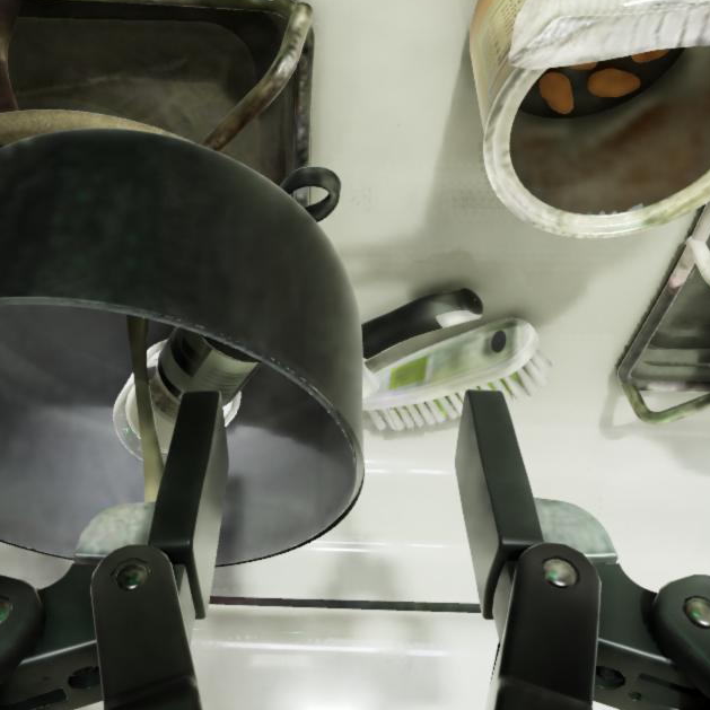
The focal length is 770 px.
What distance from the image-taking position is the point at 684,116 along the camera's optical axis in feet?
0.892

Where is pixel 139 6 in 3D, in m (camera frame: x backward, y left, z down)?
(-0.280, 0.080, -0.129)

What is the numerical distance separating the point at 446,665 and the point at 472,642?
1.7 centimetres

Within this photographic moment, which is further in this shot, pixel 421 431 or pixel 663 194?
pixel 421 431

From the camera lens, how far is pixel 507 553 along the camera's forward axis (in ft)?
0.396

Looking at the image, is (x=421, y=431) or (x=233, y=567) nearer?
(x=233, y=567)

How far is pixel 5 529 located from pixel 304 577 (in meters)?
0.192

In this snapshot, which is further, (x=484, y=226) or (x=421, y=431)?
(x=421, y=431)

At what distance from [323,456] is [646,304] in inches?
7.78

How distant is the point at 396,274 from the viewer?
375 mm

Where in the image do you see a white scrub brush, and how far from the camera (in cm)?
(414, 383), 40.2 cm

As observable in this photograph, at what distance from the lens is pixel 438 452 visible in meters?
0.474

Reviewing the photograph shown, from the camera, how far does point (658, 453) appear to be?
0.482m

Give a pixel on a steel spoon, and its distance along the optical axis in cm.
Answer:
(142, 379), 27.6 cm

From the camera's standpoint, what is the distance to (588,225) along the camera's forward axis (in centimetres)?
26.5

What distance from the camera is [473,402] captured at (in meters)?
0.144

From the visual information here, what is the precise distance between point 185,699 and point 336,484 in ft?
0.617

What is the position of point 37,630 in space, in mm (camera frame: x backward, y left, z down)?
(-106, 44, 38)

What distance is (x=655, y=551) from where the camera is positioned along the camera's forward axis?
0.457 metres
